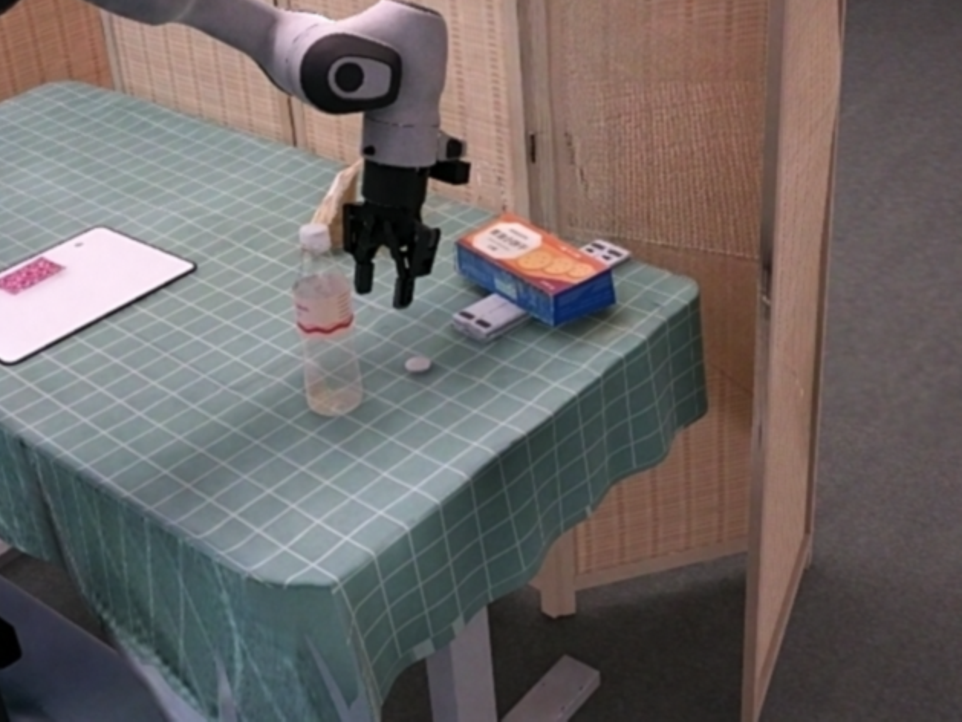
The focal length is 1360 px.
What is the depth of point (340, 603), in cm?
130.0
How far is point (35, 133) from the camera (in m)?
2.30
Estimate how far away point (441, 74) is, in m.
1.50
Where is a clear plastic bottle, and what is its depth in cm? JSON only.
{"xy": [317, 291], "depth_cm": 146.2}
